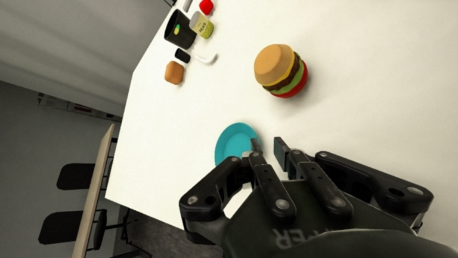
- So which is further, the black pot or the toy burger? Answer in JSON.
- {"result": "black pot"}
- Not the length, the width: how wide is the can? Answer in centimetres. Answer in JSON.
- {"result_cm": 4.3}
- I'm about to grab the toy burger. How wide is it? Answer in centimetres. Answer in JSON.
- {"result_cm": 6.9}
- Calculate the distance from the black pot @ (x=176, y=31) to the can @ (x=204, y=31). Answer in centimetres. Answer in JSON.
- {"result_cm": 10.4}
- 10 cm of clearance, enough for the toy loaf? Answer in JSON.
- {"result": true}
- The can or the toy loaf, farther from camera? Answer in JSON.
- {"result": "toy loaf"}
